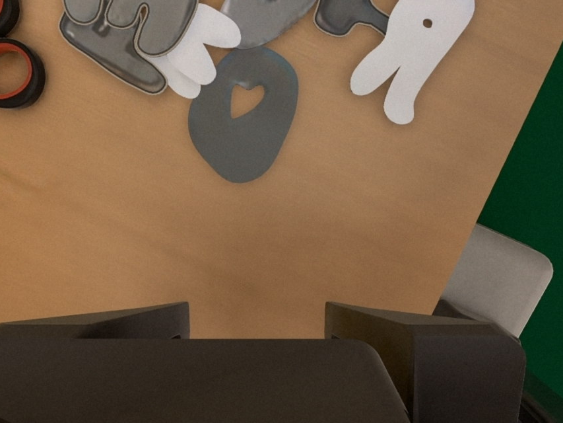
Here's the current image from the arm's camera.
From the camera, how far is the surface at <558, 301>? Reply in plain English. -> The camera is 38.4 inches from the surface at <558, 301>.
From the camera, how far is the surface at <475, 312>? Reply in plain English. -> The camera is 30.5 inches from the surface at <475, 312>.
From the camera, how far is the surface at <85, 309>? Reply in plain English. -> The camera is 8.4 inches from the surface at <85, 309>.
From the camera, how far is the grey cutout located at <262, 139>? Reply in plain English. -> The camera is 7.9 inches from the grey cutout located at <262, 139>.
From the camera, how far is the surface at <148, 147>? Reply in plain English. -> The camera is 8.0 inches from the surface at <148, 147>.
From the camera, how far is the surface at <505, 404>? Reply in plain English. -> The camera is 2.8 inches from the surface at <505, 404>.
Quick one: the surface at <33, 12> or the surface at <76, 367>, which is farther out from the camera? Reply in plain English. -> The surface at <33, 12>, I'd say.
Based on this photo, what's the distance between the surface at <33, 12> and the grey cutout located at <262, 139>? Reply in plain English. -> Around 5.2 inches.
